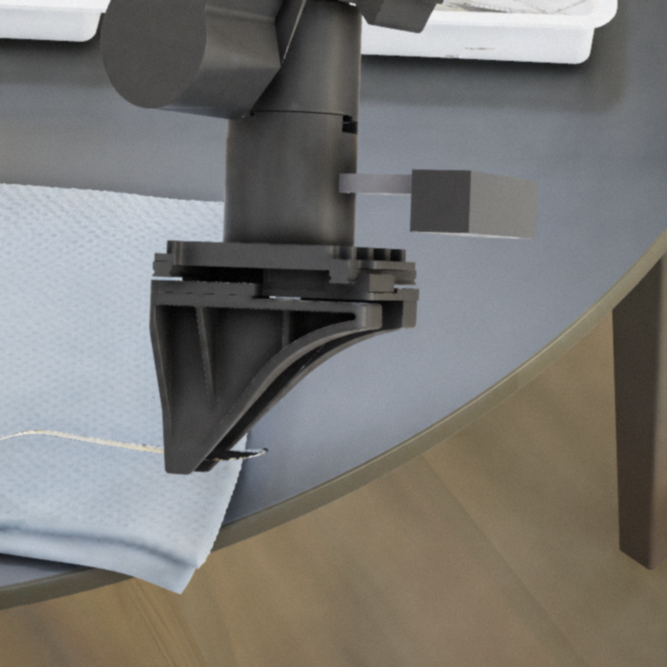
The surface at (328, 568) closer than 0.8 meters to the lens?
=> no
So how far away from us is the surface at (44, 423) in this picture? No need to be exact.
=> 1.1 meters
How far away from the viewer does the surface at (27, 276) sit? No need to be exact.
=> 1.1 meters
need distance the surface at (27, 276) to the surface at (630, 563)
No need to be exact.
=> 0.9 meters
Say the depth of the surface at (630, 563). No need to be exact.
=> 1.9 meters
Relative to the camera, is the surface at (481, 478) farther off than the surface at (615, 148)?
=> yes
Camera-to-surface at (622, 238) range? No need to be exact.
=> 1.2 meters
